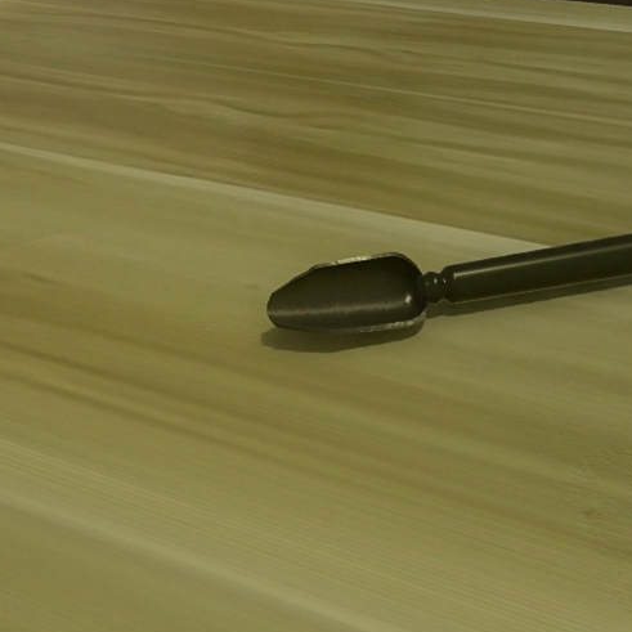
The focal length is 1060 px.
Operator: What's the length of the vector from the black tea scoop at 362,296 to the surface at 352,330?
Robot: 1.7 cm
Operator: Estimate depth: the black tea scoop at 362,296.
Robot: 31.7 cm
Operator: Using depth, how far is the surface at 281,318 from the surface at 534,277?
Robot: 7.8 cm
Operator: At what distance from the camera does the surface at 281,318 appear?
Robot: 30.6 cm
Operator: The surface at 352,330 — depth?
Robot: 30.4 cm
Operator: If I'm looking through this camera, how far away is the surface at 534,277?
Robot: 31.7 cm
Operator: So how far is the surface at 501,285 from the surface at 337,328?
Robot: 5.2 cm
